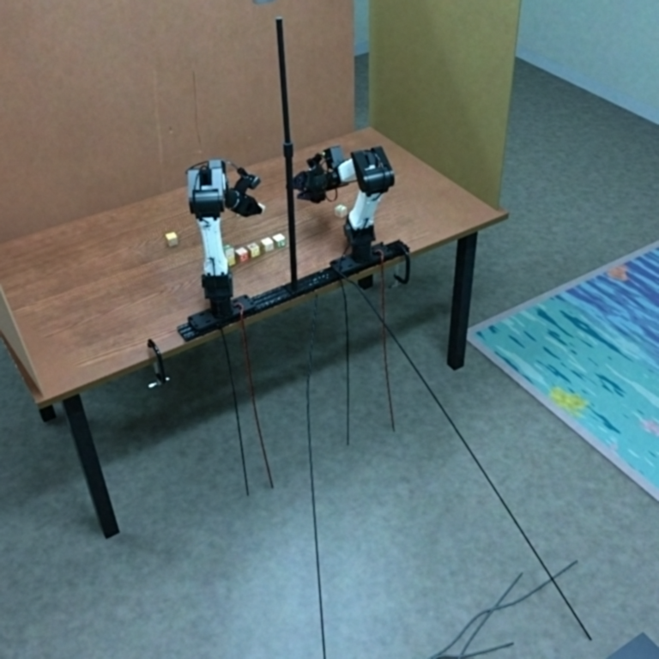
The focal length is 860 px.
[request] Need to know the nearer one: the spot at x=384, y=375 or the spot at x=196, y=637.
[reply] The spot at x=196, y=637
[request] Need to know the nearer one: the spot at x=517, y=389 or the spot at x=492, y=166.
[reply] The spot at x=492, y=166
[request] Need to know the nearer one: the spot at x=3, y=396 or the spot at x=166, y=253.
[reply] The spot at x=166, y=253
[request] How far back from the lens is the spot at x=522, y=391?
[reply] ~3.35 m
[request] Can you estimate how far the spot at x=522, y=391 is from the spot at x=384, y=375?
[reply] ~0.54 m
